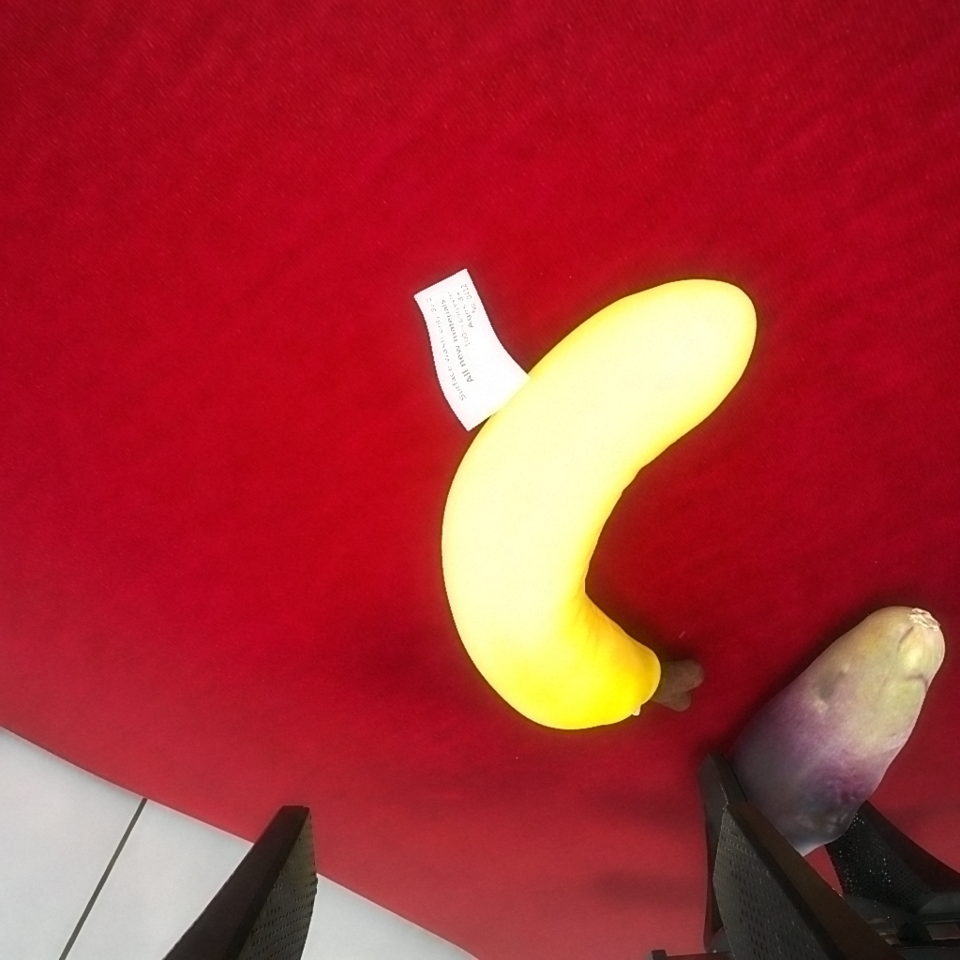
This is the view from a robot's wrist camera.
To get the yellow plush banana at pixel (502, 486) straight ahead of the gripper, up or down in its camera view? Up.
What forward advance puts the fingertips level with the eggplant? 10.1 cm.
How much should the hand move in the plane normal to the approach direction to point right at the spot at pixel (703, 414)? Right: 5.1 cm, up: 7.6 cm.
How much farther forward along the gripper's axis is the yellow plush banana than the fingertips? 6.9 cm.
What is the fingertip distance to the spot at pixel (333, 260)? 16.1 cm.
